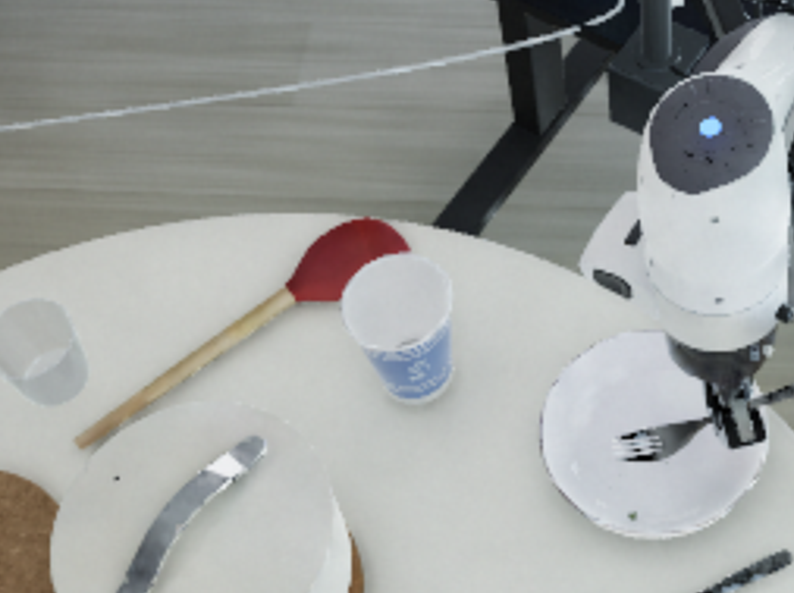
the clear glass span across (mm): 92
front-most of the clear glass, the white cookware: white cookware
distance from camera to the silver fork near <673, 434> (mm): 1116
